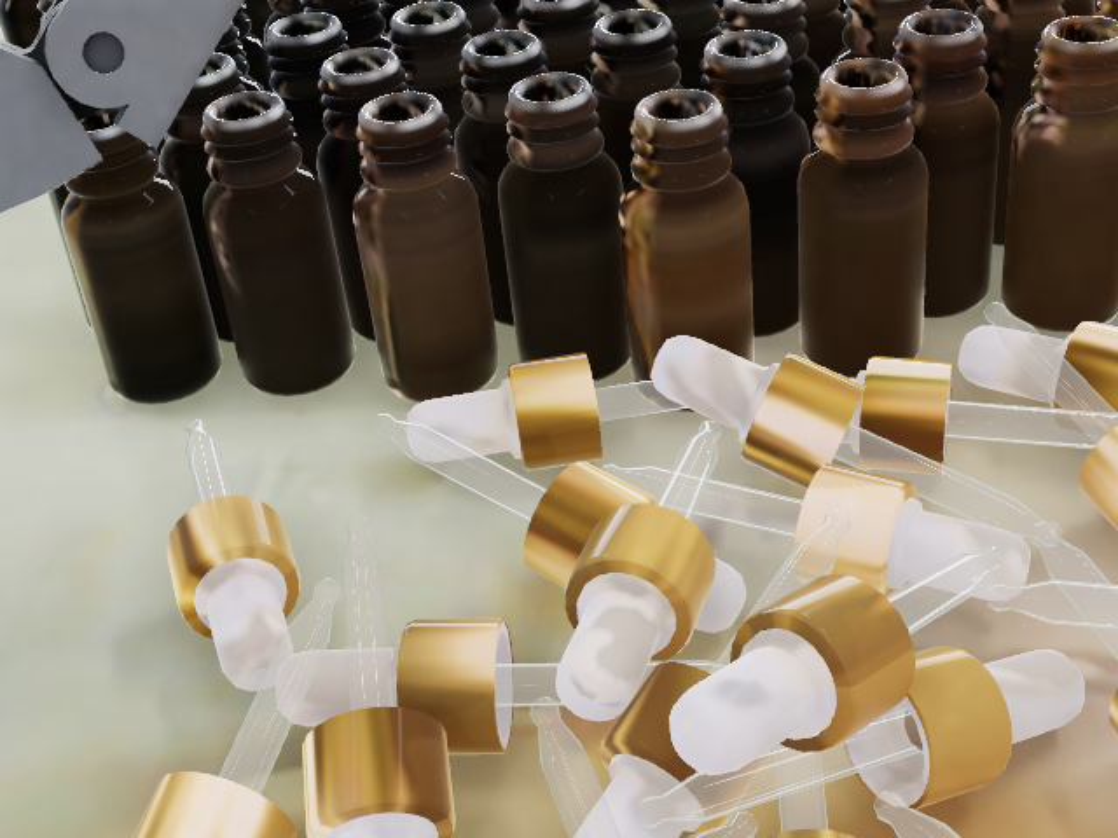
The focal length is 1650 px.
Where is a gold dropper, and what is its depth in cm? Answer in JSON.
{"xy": [717, 384], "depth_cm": 27.5}
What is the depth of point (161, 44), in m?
0.24
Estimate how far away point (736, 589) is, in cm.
25.6
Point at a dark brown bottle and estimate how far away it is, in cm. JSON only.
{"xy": [413, 191], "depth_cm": 30.1}
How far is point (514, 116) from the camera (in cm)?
29.8
